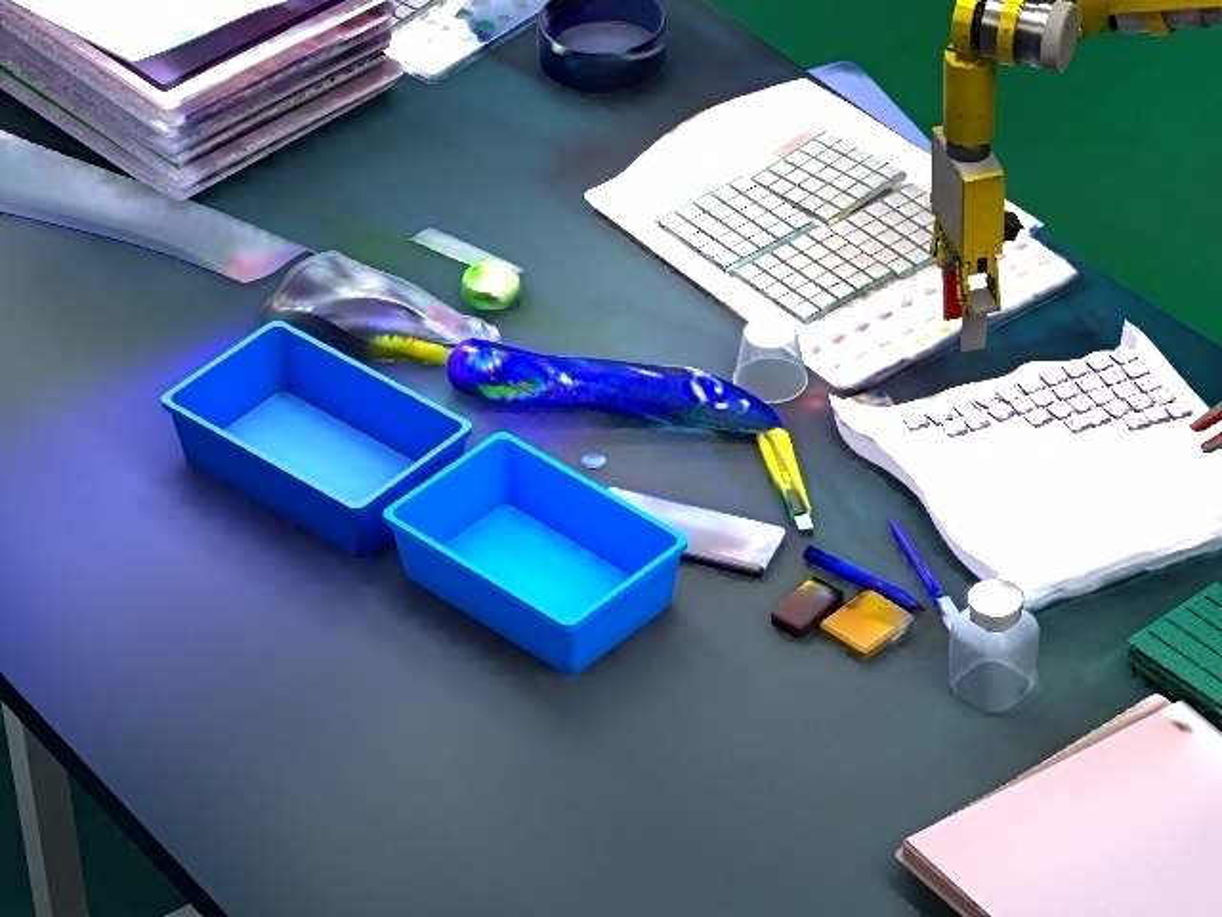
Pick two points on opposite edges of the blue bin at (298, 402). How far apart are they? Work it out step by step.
Physical size ≈ 17.3 cm
Endpoints: (267, 506), (351, 357)
Size in the image = sqrt((351 - 267)^2 + (506 - 357)^2) = 171 px
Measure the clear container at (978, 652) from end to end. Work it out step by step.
Physical size ≈ 12.1 cm
Endpoints: (994, 579), (994, 712)
Size in the image = 712 - 579 = 133 px
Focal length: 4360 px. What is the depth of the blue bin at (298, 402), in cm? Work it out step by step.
Distance from the camera = focal length * physical size / size in the image = 4360 * 17.3 / 171 = 441.1 cm
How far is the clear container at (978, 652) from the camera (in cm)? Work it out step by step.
Distance from the camera = focal length * physical size / size in the image = 4360 * 12.1 / 133 = 396.7 cm
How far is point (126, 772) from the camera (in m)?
3.89
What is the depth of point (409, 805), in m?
3.85
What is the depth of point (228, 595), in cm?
407.5
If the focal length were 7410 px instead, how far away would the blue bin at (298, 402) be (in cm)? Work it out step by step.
Distance from the camera = focal length * physical size / size in the image = 7410 * 17.3 / 171 = 749.7 cm
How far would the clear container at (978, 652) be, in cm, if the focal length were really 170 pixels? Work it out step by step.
Distance from the camera = focal length * physical size / size in the image = 170 * 12.1 / 133 = 15.5 cm
